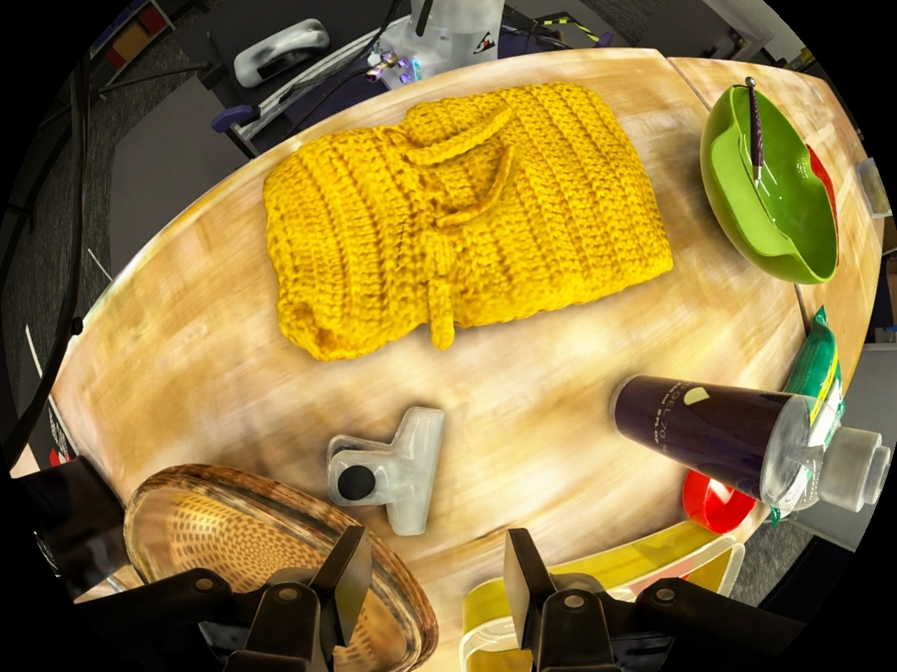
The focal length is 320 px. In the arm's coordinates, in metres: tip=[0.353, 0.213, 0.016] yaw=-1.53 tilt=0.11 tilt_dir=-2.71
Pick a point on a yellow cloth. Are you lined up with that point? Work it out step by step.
Yellow cloth: at (394, 243)
Going straight down, the gripper lands at: (435, 455)
Error right in the image: about -0.023 m
Error up in the image: about 0.126 m
Image right, in the arm's axes = (cos(yaw), sin(yaw)) = (cos(-1.53), sin(-1.53)) = (0.041, -0.999)
Image up, in the arm's axes = (-sin(yaw), cos(yaw)) = (0.999, 0.041)
Move = error right * image right + error up * image up = -0.023 * (0.041, -0.999) + 0.126 * (0.999, 0.041) = (0.125, 0.028) m
Target = tip + move = (0.353, 0.213) + (0.125, 0.028) = (0.478, 0.241) m
Distance to move = sqrt(0.125^2 + 0.028^2) = 0.128 m
Lined up (within 0.02 m)? 0.128 >= 0.02, so no
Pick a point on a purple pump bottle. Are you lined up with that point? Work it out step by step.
Purple pump bottle: at (710, 437)
Going straight down, the gripper lands at: (435, 455)
Error right in the image: about 0.120 m
Error up in the image: about 0.026 m
Image right, in the arm's axes = (cos(yaw), sin(yaw)) = (cos(-1.53), sin(-1.53)) = (0.041, -0.999)
Image up, in the arm's axes = (-sin(yaw), cos(yaw)) = (0.999, 0.041)
Move = error right * image right + error up * image up = 0.120 * (0.041, -0.999) + 0.026 * (0.999, 0.041) = (0.031, -0.119) m
Target = tip + move = (0.353, 0.213) + (0.031, -0.119) = (0.384, 0.094) m
Distance to move = sqrt(0.031^2 + (-0.119)^2) = 0.123 m
Lined up (within 0.02 m)? 0.123 >= 0.02, so no
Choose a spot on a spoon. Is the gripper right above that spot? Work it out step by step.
Spoon: at (757, 166)
Going straight down, the gripper lands at: (435, 455)
Error right in the image: about 0.295 m
Error up in the image: about 0.229 m
Image right, in the arm's axes = (cos(yaw), sin(yaw)) = (cos(-1.53), sin(-1.53)) = (0.041, -0.999)
Image up, in the arm's axes = (-sin(yaw), cos(yaw)) = (0.999, 0.041)
Move = error right * image right + error up * image up = 0.295 * (0.041, -0.999) + 0.229 * (0.999, 0.041) = (0.241, -0.285) m
Target = tip + move = (0.353, 0.213) + (0.241, -0.285) = (0.594, -0.072) m
Distance to move = sqrt(0.241^2 + (-0.285)^2) = 0.373 m
Lined up (within 0.02 m)? 0.373 >= 0.02, so no
